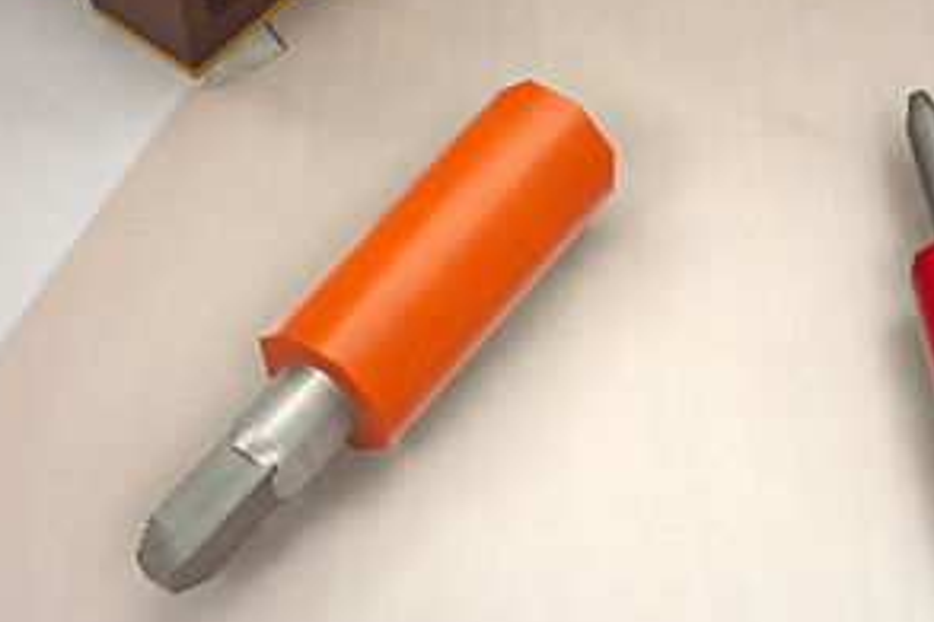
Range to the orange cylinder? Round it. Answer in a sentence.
As far as I can tell, the orange cylinder is 18 centimeters from the camera.
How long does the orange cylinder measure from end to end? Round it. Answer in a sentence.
A ruler laid along the orange cylinder would read about 7 centimeters.
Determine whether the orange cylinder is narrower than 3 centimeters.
yep
